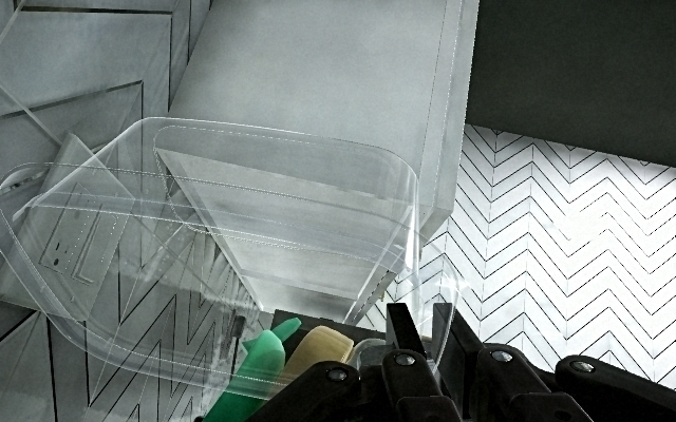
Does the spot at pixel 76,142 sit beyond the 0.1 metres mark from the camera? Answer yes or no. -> yes
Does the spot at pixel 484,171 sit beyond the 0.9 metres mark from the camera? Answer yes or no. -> yes
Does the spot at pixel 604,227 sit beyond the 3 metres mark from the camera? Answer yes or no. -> no
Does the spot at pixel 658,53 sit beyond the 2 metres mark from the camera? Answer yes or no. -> no
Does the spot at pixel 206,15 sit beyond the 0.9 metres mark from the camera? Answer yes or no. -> no
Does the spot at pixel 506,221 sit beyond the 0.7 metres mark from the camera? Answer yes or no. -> yes
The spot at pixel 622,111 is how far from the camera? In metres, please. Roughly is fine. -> 1.6 metres
